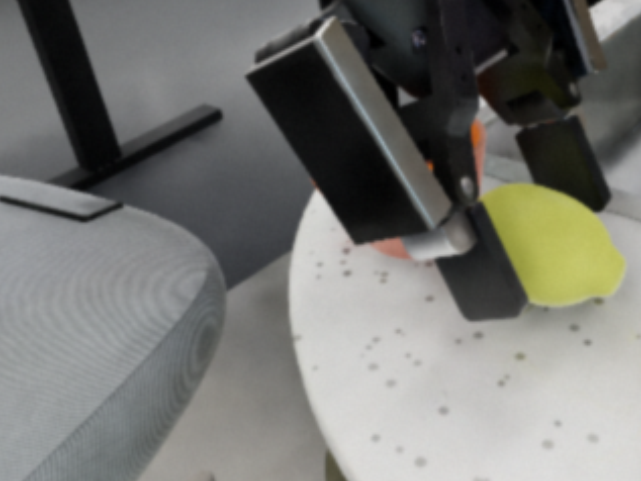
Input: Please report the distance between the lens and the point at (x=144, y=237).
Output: Around 547 mm.
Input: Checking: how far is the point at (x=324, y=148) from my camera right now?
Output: Around 196 mm.
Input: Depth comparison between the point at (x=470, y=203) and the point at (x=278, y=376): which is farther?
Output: The point at (x=278, y=376).
